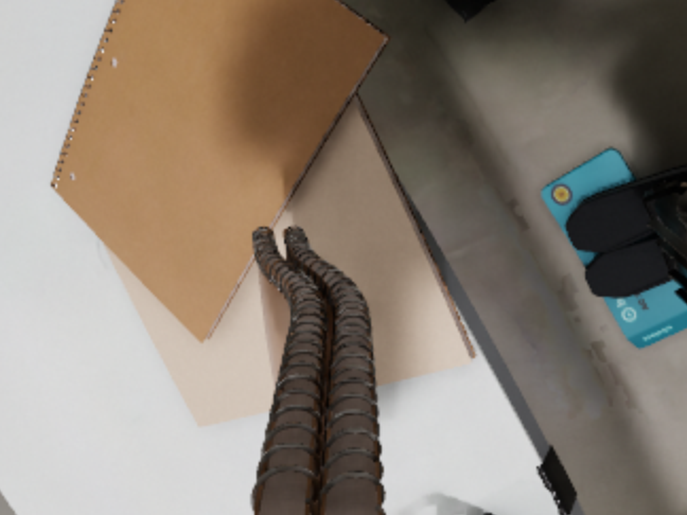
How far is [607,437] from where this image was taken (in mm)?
1206

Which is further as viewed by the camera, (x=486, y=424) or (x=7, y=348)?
(x=7, y=348)

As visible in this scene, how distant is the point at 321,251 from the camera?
455 mm

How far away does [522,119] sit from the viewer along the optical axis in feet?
3.628

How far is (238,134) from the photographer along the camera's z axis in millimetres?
444

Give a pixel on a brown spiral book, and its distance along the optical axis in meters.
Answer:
[223, 39], 0.430 meters

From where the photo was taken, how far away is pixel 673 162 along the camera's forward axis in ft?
3.301

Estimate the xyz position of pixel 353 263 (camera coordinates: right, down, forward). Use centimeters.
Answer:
(0.6, 0.4, 44.7)

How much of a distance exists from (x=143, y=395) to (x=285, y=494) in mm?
543

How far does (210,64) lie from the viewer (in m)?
0.440

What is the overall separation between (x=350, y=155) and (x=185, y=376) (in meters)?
0.251

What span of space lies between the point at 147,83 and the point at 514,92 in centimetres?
76.4

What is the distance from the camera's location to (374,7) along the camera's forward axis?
1161 mm

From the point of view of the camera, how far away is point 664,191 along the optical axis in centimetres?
92.4

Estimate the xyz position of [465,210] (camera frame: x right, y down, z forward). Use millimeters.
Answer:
(212, -83, 1207)

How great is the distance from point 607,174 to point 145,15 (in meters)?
0.810

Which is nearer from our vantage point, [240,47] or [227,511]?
[240,47]

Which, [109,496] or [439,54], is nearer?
[109,496]
